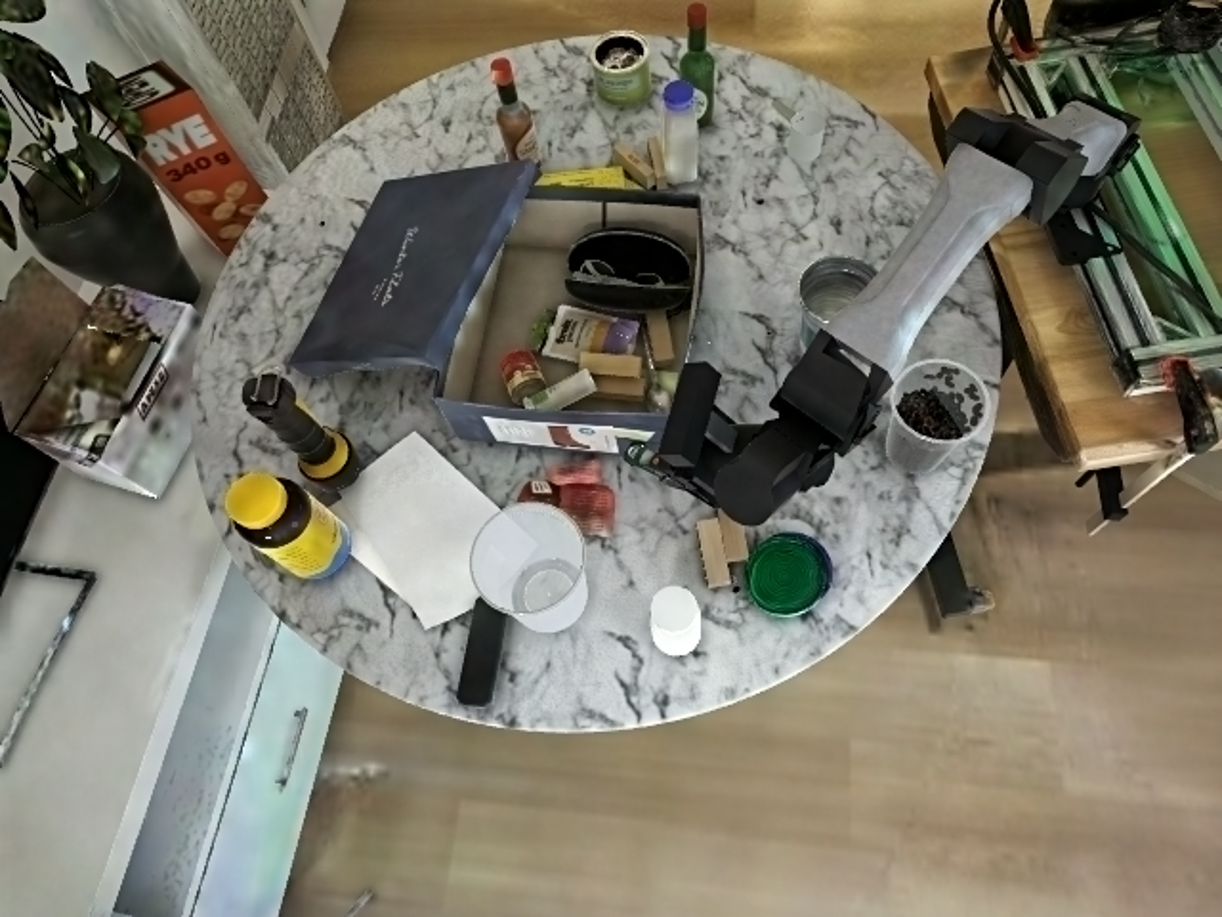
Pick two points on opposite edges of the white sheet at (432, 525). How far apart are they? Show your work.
Real size ≈ 13.8 cm
Edge pixels: (382, 559), (482, 494)
Size in the image = √((482 − 382)² + (559 − 494)²) = 119 px
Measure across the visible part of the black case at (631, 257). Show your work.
Real size ≈ 10.6 cm
Edge pixels: (624, 311), (636, 227)
Size in the image = √((636 − 624)² + (311 − 227)²) = 85 px
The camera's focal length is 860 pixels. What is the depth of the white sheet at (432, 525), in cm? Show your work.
Depth = focal length × real size / size in the image = 860 × 13.8 / 119 = 99.7 cm
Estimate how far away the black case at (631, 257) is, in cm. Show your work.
Depth = focal length × real size / size in the image = 860 × 10.6 / 85 = 107.2 cm
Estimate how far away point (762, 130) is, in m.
1.228
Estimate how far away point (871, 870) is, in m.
1.480
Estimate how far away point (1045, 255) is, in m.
1.032
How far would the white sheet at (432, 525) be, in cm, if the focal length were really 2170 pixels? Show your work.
Depth = focal length × real size / size in the image = 2170 × 13.8 / 119 = 251.6 cm
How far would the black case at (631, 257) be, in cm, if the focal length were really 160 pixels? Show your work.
Depth = focal length × real size / size in the image = 160 × 10.6 / 85 = 20.0 cm
